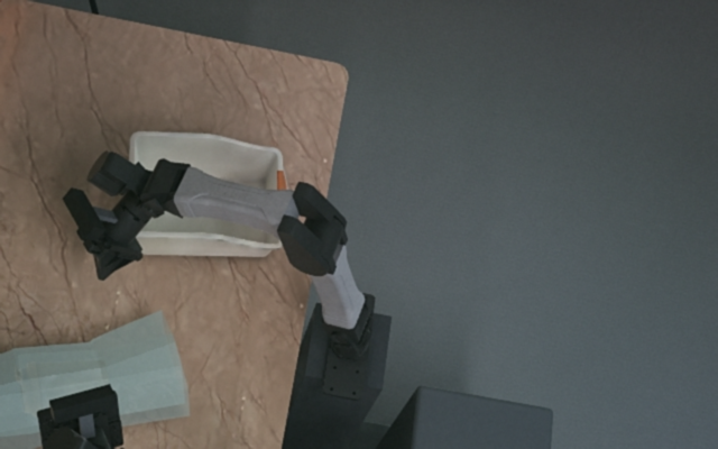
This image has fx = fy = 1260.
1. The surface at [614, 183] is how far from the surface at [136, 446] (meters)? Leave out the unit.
1.69
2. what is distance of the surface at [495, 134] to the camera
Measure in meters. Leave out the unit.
3.36
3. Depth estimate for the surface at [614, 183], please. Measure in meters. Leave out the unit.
3.36
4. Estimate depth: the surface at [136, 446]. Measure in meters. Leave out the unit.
2.13
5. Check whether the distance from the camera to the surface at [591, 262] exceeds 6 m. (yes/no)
No
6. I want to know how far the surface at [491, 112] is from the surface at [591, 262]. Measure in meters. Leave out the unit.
0.48
